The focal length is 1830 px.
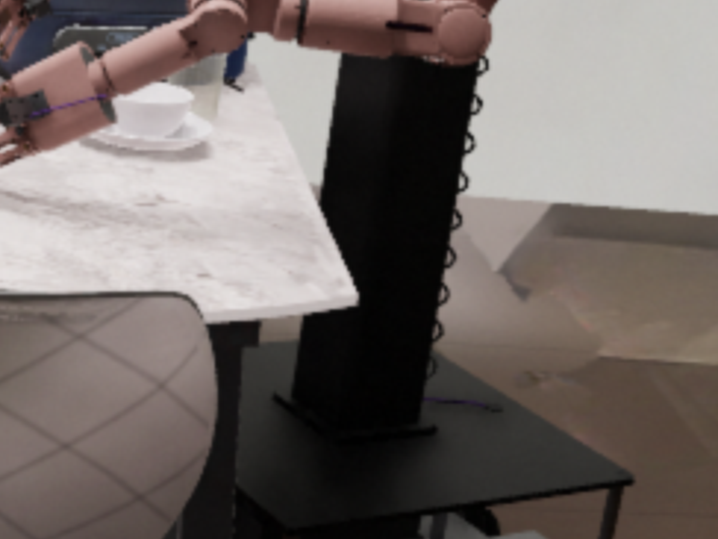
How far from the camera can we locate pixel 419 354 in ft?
8.267

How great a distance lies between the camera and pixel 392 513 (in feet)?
7.528

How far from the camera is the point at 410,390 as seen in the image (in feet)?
8.309

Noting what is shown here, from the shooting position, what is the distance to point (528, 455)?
2544 millimetres

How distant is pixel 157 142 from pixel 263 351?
0.720 metres

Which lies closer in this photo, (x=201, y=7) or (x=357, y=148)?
(x=201, y=7)

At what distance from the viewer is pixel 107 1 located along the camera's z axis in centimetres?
239.8

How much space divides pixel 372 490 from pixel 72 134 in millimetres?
732

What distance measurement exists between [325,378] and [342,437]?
0.294 ft

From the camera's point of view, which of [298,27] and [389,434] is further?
[389,434]

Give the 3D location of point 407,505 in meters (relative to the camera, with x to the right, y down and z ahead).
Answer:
(0.061, 0.298, 2.325)

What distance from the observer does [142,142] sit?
211.1 cm

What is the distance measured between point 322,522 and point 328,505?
0.176ft

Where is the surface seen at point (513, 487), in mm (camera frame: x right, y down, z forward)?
(203, 287, 2430)

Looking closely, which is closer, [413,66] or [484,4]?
[484,4]

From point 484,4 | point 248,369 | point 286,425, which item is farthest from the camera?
point 248,369

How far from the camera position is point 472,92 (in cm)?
241.9

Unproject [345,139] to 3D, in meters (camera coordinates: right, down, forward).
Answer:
(-0.018, -0.172, 2.440)

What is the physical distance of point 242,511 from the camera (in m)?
2.451

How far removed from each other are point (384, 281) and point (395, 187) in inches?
5.16

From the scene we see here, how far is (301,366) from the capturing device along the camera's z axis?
8.395 ft

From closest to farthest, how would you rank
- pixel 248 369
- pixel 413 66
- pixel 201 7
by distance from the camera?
pixel 201 7
pixel 413 66
pixel 248 369

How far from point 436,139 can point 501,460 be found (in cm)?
45.1
